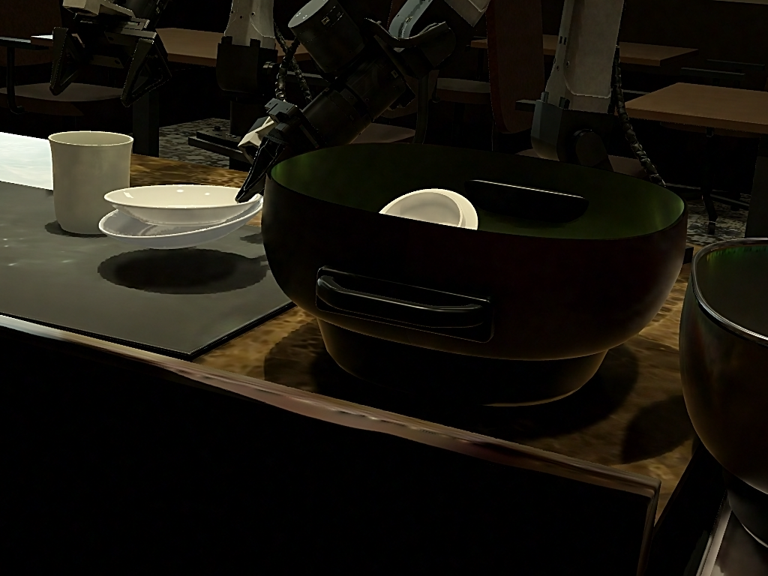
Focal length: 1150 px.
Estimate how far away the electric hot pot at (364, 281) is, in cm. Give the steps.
Real size ≈ 29.0 cm
Edges: (264, 250), (665, 300)
Apparent size = √((665 − 264)² + (300 − 250)²) = 404 px
Distance from the camera = focal length × real size / apparent size = 1150 × 29.0 / 404 = 82.5 cm
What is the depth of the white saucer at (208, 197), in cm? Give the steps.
Real size ≈ 12.8 cm
Edges: (112, 205), (251, 205)
Apparent size = 251 − 112 = 139 px
Distance from the camera = focal length × real size / apparent size = 1150 × 12.8 / 139 = 105.9 cm
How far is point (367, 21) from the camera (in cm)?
112.0
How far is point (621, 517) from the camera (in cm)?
59.7
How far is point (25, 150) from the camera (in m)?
1.68
